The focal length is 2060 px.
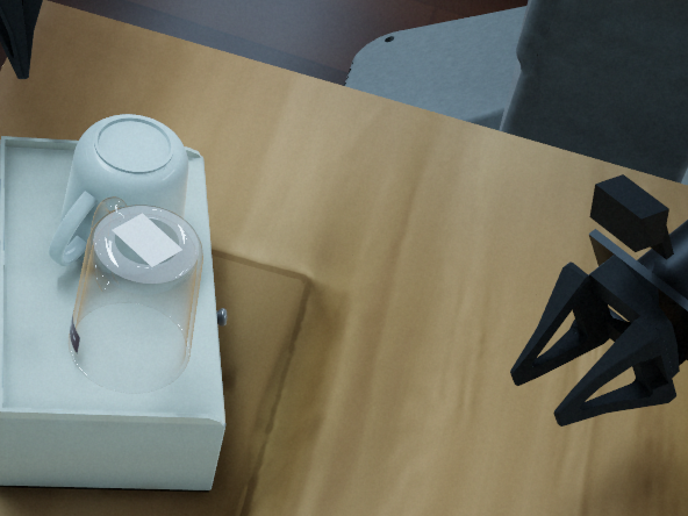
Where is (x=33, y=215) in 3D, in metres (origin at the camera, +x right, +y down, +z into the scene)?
(-0.202, -0.028, 1.336)

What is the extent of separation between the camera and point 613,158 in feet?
5.903

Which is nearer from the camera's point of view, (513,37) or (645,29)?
(645,29)

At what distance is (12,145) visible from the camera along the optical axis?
1374 mm

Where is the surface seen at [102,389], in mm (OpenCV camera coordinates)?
(-147, 80, 1249)

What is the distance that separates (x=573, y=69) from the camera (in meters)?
1.740

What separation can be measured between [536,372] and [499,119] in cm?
80.2

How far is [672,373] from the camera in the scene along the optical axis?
1.264m

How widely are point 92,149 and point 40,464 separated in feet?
0.645

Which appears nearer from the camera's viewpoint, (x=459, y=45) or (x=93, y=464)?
(x=93, y=464)

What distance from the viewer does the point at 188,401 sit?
1.255 m

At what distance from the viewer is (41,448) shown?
1245 millimetres

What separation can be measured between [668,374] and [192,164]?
35.7 cm

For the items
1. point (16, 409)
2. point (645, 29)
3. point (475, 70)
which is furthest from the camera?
point (475, 70)

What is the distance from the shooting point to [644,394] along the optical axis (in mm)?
1274

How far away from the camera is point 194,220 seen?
1.360m

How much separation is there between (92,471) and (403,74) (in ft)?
3.229
